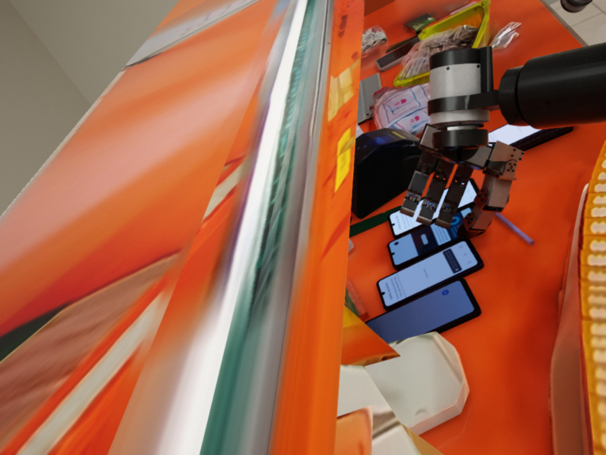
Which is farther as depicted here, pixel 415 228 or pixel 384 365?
pixel 415 228

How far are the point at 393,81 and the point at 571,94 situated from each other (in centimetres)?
93.5

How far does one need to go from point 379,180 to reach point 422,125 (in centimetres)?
19.7

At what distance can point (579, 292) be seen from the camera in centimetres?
62.0

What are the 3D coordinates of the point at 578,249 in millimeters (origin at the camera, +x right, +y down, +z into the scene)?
(309, 24, 666)

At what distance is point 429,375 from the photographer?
752 millimetres

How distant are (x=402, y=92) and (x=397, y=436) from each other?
101.3cm

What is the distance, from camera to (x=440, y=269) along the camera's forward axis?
3.034 feet

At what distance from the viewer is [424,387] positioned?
743 millimetres

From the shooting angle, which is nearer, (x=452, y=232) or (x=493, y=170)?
(x=493, y=170)

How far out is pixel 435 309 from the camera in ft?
2.836

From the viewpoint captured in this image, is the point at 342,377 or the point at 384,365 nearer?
the point at 342,377

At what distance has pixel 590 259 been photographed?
64.6cm

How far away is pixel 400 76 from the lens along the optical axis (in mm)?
1432

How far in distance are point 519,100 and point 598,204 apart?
207 millimetres

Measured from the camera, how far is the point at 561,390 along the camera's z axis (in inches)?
24.86

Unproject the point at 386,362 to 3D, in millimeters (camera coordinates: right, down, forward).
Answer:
(113, 181, 798)

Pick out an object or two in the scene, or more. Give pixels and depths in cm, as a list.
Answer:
- clear plastic bag (509,34): 144.2 cm
